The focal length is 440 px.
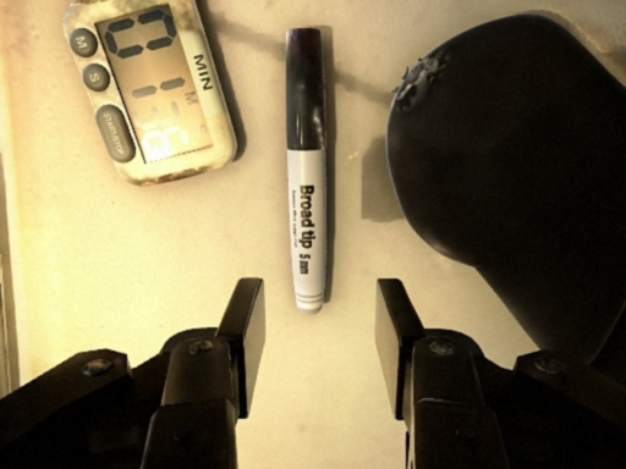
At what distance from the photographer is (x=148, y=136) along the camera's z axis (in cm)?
20.6

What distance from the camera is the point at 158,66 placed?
7.75 inches

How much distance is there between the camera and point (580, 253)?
18.6 cm

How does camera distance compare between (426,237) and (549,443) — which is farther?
(426,237)

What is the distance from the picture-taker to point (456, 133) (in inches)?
6.99

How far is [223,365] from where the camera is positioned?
0.082 m

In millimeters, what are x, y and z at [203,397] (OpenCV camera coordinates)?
(-18, 27, 73)

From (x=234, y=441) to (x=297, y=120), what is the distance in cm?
16.0

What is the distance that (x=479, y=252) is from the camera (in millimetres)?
190

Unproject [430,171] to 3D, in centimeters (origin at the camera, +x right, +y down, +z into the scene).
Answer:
(4.9, -2.6, 18.3)

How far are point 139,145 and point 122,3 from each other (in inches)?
2.39

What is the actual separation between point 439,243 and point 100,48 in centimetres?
17.3

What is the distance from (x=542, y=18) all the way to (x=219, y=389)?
18.3cm

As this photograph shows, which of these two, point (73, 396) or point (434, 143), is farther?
point (434, 143)

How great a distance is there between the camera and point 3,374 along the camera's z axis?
9.73 inches

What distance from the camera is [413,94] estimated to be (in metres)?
0.179

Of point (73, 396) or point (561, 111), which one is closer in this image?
point (73, 396)
